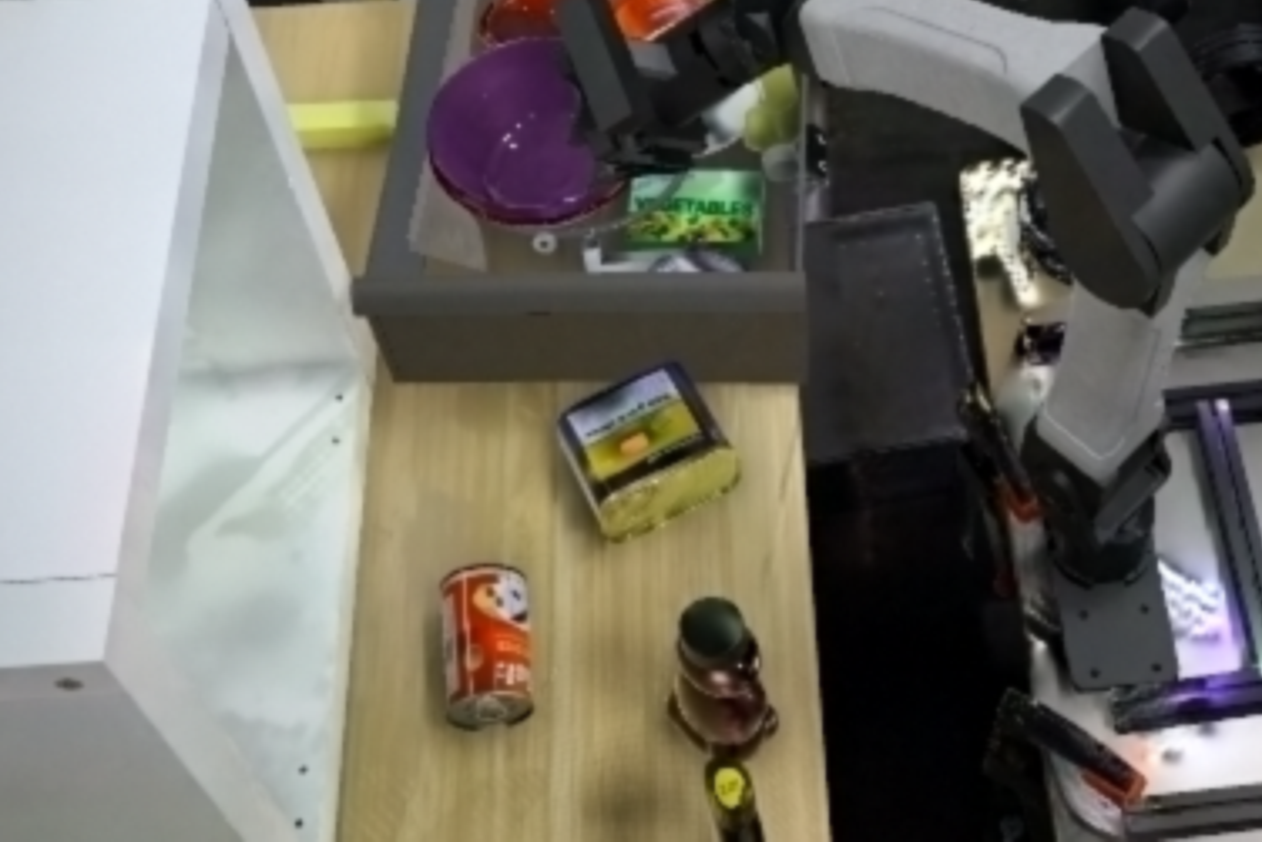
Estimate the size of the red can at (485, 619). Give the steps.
Physical size ~ 9.7 cm
Opposite edges: (482, 563), (491, 723)
Size in the image = sqrt((491 - 482)**2 + (723 - 563)**2) = 160 px
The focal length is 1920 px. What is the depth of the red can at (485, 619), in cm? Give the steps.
Distance from the camera = focal length * physical size / size in the image = 1920 * 9.7 / 160 = 116.4 cm
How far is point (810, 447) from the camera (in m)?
2.094
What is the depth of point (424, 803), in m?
1.160
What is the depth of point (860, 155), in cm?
253.5
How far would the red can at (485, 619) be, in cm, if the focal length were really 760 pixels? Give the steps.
Distance from the camera = focal length * physical size / size in the image = 760 * 9.7 / 160 = 46.1 cm
